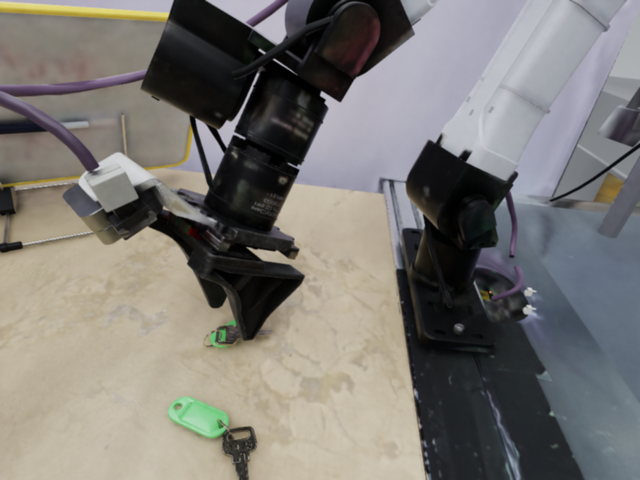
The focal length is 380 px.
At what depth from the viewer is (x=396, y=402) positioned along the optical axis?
31.7 cm

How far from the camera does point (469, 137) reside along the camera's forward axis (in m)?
0.327

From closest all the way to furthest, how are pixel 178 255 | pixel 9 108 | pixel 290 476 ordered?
pixel 9 108 → pixel 290 476 → pixel 178 255

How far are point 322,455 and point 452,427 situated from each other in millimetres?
105

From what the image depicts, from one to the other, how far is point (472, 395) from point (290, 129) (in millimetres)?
265

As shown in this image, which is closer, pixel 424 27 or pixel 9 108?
pixel 9 108

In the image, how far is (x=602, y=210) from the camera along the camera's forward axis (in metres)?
0.656

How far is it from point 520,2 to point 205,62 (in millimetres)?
522

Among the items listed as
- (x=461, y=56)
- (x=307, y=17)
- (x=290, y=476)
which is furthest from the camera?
(x=461, y=56)

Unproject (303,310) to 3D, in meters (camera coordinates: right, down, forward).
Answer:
(-0.017, 0.074, 0.398)

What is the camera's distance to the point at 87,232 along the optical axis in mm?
471

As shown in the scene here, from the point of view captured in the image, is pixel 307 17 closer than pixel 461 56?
Yes

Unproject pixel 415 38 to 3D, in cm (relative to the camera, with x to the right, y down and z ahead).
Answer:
(14.5, -30.4, 57.4)

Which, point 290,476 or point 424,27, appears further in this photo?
point 424,27

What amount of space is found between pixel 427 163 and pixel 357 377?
0.683 ft

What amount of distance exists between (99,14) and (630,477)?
0.575 meters

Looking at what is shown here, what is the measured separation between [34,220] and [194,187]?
8.38 inches

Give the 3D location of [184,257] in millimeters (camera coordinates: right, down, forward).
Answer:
(-162, 21, 455)

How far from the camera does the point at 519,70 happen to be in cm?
29.9

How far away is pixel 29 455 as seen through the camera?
257mm

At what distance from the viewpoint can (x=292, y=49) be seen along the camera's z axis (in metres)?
0.294

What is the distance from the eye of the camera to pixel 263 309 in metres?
0.332

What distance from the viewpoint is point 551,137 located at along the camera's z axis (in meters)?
0.638
